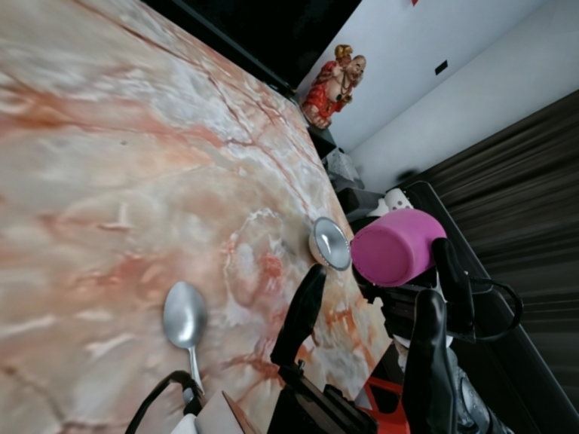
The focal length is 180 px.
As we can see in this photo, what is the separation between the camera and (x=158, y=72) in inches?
13.38

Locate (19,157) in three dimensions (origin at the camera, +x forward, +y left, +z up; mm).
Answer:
(176, 266, 59)

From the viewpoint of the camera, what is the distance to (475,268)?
51.73 inches

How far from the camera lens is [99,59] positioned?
27.4 cm

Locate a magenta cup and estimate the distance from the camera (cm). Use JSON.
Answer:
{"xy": [408, 235], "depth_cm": 14.6}

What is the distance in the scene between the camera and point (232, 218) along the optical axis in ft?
0.99

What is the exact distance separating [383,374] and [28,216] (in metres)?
1.70

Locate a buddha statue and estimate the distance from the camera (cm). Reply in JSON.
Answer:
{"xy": [321, 97], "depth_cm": 121.9}

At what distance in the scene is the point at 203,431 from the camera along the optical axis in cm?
7.0

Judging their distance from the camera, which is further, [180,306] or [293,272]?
[293,272]

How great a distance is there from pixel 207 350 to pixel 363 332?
333 mm

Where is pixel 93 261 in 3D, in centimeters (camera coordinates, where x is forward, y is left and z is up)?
(17.7, 19.4, -4.4)

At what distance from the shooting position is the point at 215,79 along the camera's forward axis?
1.490 feet

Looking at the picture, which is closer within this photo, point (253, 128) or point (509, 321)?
point (253, 128)

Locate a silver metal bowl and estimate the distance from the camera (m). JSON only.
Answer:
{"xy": [332, 237], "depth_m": 0.446}

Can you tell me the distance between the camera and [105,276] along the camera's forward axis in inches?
7.02

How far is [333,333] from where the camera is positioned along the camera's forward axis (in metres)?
0.34

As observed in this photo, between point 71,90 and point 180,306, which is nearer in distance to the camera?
point 180,306

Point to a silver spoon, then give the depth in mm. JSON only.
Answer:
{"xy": [190, 326], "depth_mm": 192}

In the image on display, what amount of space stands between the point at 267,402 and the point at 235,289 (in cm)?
13.9
